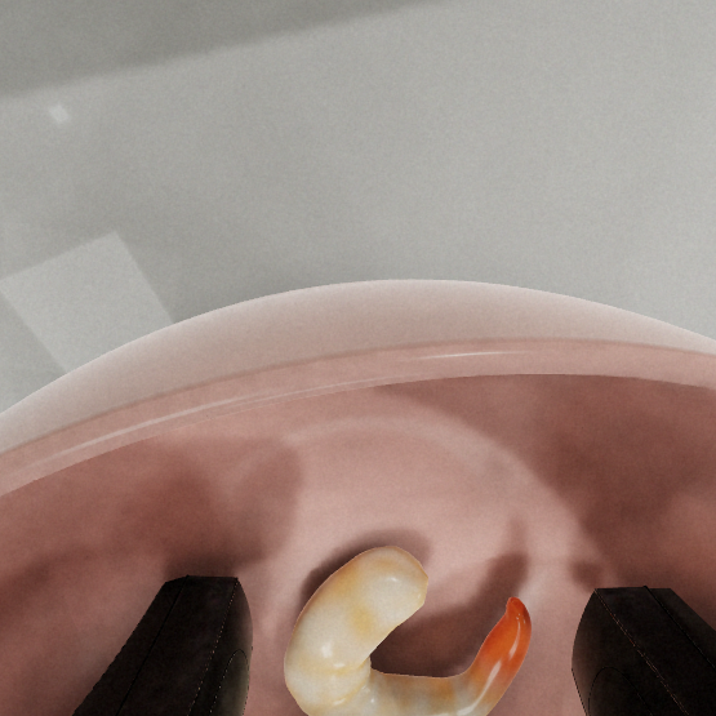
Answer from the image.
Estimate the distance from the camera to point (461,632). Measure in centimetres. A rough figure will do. 12
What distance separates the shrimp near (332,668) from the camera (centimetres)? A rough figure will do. 10
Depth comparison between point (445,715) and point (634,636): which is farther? point (445,715)
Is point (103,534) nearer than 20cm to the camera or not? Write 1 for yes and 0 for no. 1
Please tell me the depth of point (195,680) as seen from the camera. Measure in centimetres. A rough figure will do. 8
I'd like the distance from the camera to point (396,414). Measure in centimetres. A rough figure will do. 9
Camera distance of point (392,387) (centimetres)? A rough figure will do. 9
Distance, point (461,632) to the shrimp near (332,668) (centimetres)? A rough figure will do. 3
